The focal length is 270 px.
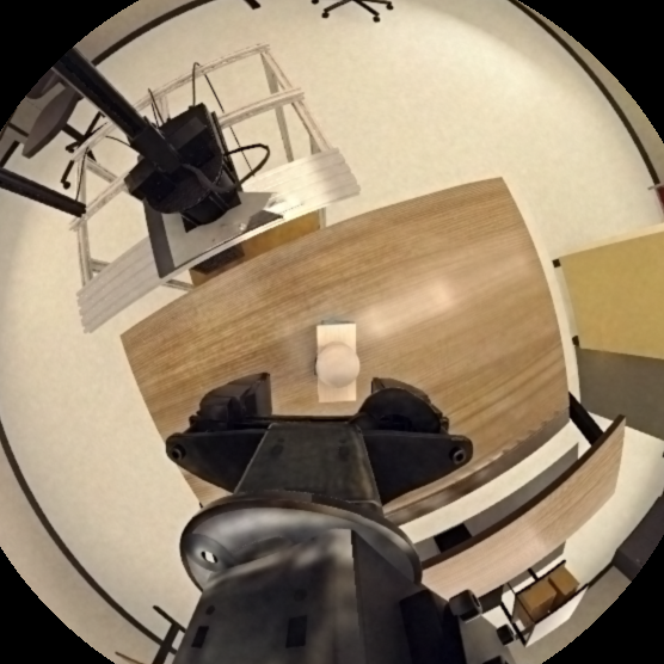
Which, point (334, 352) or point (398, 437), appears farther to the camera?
point (334, 352)

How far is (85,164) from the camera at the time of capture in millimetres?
337

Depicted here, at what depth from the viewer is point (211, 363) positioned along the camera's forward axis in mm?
320

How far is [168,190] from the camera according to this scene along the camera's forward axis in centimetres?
22.9

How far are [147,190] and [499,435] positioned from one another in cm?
55.3

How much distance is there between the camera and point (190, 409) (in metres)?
0.321

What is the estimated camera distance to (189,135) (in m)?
0.187

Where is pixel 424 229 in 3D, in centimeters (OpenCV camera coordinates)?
(12.0, -13.3, 31.8)

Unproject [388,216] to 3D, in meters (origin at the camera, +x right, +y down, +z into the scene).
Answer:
(0.073, -0.148, 0.316)

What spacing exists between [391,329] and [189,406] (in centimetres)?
28.8

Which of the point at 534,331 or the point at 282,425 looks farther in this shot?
the point at 534,331

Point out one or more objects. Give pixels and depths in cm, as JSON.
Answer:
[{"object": "natural wood cylinder", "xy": [337, 372], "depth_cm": 17.1}]

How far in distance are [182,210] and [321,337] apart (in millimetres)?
211

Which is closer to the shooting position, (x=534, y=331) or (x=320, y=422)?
(x=320, y=422)

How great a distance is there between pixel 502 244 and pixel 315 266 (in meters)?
0.270

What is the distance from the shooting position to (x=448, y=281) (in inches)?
12.61

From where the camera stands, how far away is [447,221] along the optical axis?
0.317 m

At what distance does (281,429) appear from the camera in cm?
7.2
